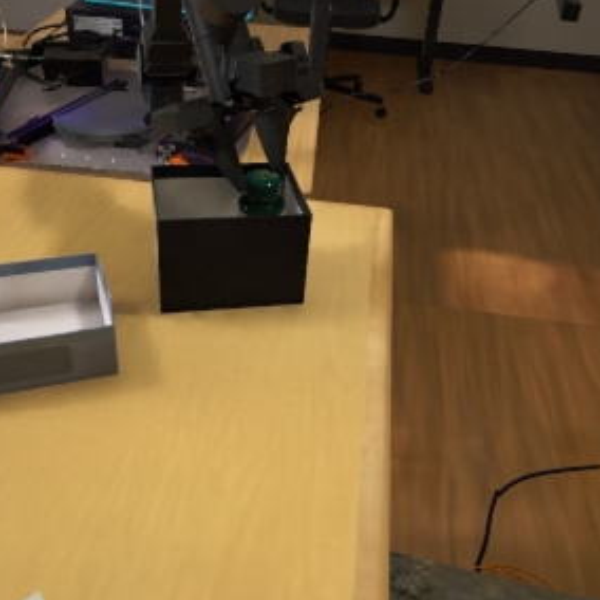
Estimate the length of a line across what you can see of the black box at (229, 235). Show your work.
Actual size ≈ 15.2 cm
Endpoints: (154, 239), (310, 231)
Size in the image = √((310 - 154)² + (239 - 231)²) = 156 px
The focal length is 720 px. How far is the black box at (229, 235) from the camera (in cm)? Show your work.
Distance = focal length × actual size / size in the image = 720 × 15.2 / 156 = 70.2 cm
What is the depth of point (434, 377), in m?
1.863
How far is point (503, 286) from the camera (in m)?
2.239
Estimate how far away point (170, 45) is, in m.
1.036
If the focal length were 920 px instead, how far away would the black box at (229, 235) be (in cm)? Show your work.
Distance = focal length × actual size / size in the image = 920 × 15.2 / 156 = 89.6 cm
